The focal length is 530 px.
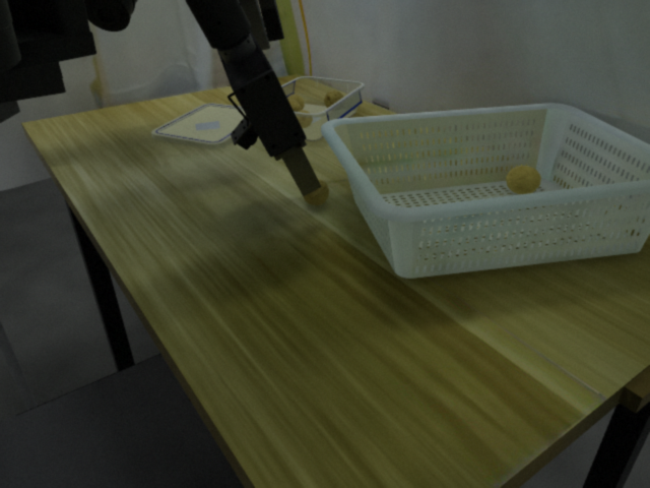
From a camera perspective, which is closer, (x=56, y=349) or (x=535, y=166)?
(x=535, y=166)

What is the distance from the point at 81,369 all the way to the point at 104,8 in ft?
3.453

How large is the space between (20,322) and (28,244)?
50.1 centimetres

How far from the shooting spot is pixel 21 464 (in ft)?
2.774

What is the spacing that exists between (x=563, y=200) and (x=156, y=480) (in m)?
0.711

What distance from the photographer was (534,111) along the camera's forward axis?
0.727 meters

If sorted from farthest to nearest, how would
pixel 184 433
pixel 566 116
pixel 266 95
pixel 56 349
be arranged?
pixel 56 349, pixel 184 433, pixel 566 116, pixel 266 95

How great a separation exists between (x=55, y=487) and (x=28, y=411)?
185mm

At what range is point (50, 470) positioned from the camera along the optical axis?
32.89 inches

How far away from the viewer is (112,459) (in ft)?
2.794

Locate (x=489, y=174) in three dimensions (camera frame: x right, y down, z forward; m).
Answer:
(0.231, -0.098, 0.741)

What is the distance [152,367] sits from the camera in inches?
40.30

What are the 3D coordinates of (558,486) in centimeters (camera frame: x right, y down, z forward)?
(51.1, 53.1, 115.5)

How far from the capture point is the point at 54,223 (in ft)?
7.124

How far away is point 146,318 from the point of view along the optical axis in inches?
19.95

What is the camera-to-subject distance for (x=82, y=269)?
1.882 m

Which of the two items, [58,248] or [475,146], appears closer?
[475,146]

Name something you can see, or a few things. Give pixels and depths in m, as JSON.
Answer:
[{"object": "white plastic basket", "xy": [413, 222], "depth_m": 0.496}, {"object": "clear lid", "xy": [211, 124], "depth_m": 0.951}, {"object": "walnut", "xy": [516, 177], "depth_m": 0.692}]
